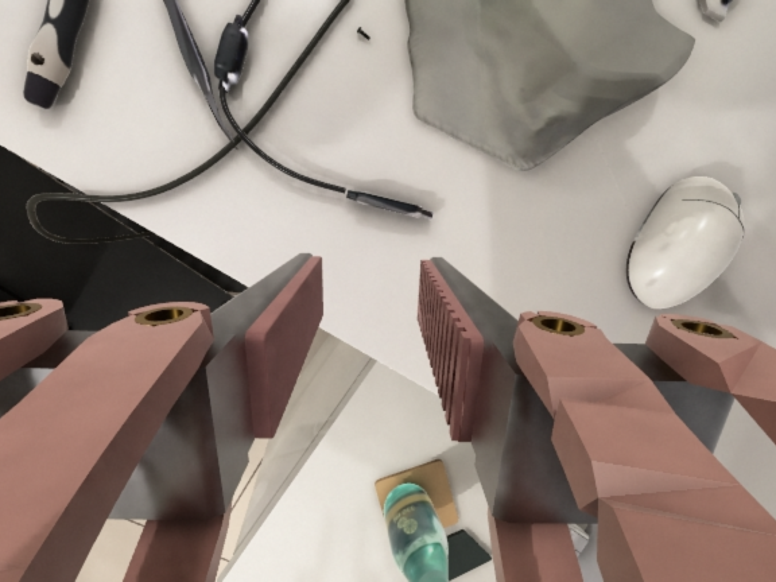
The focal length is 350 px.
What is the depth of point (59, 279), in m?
0.598
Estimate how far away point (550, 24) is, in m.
0.242
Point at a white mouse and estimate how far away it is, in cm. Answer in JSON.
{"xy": [671, 255], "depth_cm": 24.6}
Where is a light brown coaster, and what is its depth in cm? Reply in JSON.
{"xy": [431, 481], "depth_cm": 48.4}
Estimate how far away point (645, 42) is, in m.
0.246
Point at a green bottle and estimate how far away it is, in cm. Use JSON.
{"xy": [423, 562], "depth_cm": 36.1}
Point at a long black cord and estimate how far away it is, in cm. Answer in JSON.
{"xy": [210, 162], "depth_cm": 21.0}
